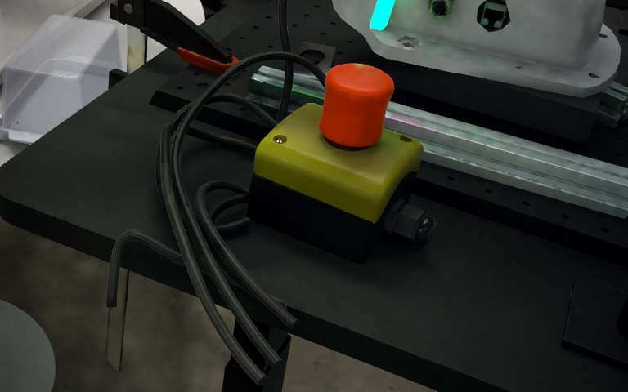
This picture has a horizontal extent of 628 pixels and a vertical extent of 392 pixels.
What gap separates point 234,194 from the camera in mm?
518

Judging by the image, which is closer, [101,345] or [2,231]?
[101,345]

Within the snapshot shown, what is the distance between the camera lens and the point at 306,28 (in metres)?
0.707

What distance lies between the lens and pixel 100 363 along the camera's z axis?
4.910 ft

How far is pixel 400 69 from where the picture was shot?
580 millimetres

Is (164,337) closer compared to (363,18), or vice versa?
(363,18)

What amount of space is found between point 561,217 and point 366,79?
6.60 inches

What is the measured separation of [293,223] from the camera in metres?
0.485

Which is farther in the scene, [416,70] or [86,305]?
[86,305]

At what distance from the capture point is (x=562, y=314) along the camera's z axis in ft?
1.538

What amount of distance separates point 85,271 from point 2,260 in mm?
169

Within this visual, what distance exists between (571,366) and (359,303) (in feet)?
0.386

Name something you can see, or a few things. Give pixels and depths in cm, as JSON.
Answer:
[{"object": "emergency stop box", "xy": [305, 200], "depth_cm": 47.3}]

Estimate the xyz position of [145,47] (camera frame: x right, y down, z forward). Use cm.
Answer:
(-13.3, -11.7, 64.4)

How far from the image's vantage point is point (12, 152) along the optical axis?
78.7 centimetres

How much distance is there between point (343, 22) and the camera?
0.728 metres

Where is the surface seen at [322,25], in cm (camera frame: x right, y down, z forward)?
(0.7, -14.9, 71.6)
